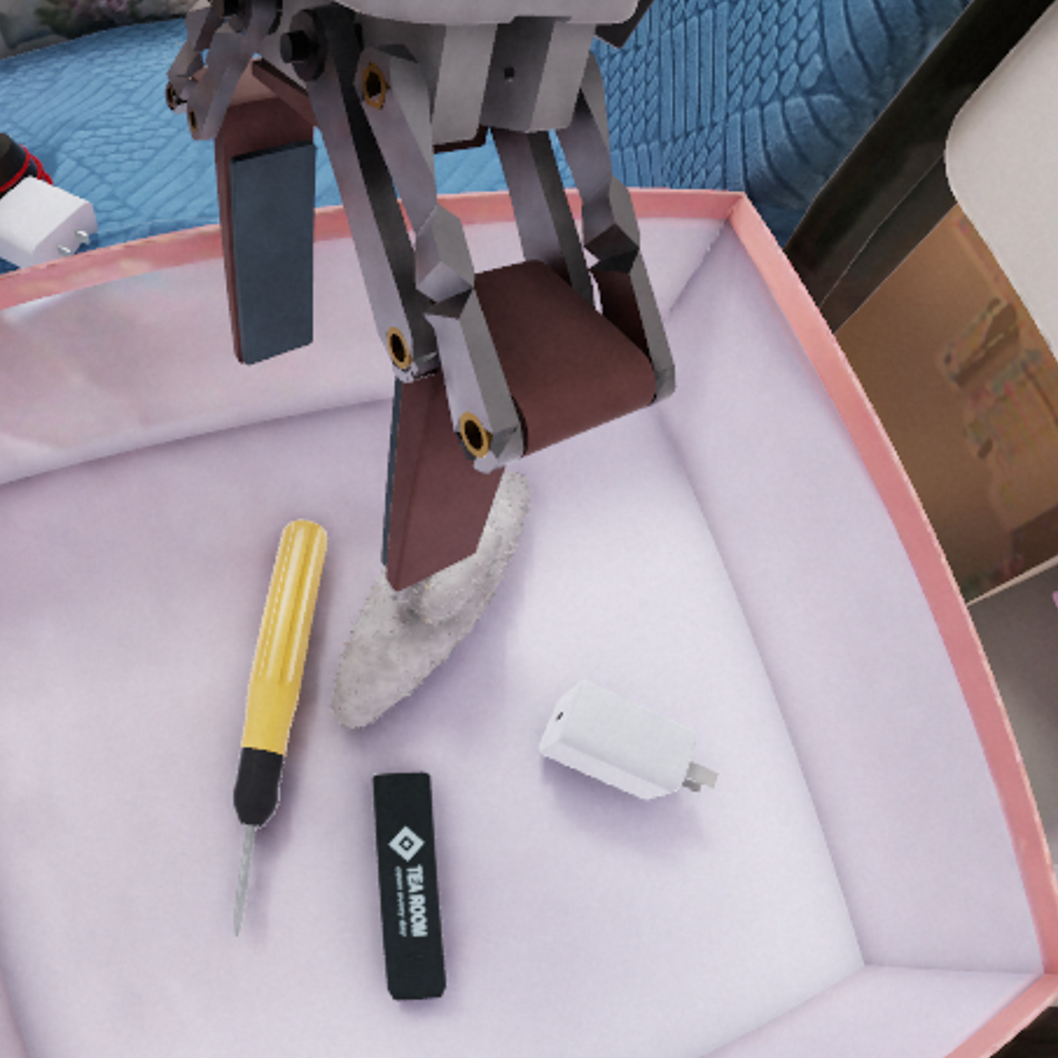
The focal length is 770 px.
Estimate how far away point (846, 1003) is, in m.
0.26
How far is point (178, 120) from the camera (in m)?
0.37
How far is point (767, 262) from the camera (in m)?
0.26
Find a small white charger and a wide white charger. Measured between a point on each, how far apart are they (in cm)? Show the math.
Small white charger: pixel (582, 739), depth ≈ 25.3 cm
Wide white charger: pixel (26, 216), depth ≈ 29.7 cm
Difference across the image ≈ 35.8 cm
Depth difference = 29.7 - 25.3 = 4.4 cm
Straight-line distance = √(difference across the image² + depth difference²) = √(35.8² + 4.4²) = 36.1 cm
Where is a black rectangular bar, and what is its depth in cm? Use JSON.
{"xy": [395, 855], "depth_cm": 24.9}
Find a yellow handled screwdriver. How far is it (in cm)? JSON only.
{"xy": [276, 680], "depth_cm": 25.5}
